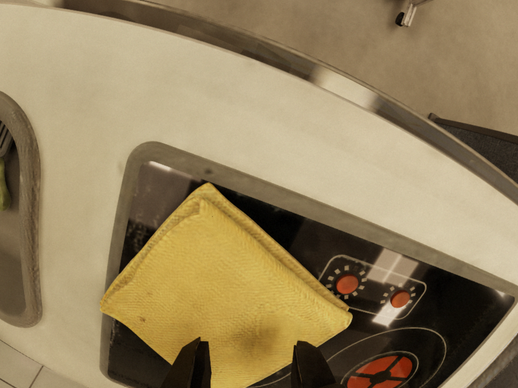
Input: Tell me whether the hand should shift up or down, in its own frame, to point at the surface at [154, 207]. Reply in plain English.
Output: In the gripper's frame, pointing straight at the surface at [154, 207] requires the gripper to move up.
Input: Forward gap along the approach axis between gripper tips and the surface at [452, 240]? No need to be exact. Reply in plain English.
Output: The surface at [452, 240] lies ahead of the gripper tips, along the gripper axis, by 3 centimeters.
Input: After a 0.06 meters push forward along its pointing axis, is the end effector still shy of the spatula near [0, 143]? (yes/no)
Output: Yes
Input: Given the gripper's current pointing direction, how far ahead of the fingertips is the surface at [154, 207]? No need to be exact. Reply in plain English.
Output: The forward distance from the fingertips along the tool axis to the surface at [154, 207] is 3 centimeters.
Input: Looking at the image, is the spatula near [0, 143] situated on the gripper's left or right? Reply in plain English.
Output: Horizontally, the spatula near [0, 143] is offset from the gripper to the left.
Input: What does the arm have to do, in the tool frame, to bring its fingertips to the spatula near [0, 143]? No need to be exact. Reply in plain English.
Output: The hand-frame displacement from the fingertips to the spatula near [0, 143] is 20 centimeters to the left, 10 centimeters up and 8 centimeters forward.
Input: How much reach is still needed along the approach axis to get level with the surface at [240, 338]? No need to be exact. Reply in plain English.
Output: The approach depth from the fingertips to the surface at [240, 338] is about 2 centimeters.
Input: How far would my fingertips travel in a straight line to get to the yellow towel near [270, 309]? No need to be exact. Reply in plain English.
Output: The yellow towel near [270, 309] lies roughly 3 centimeters from the fingertips.
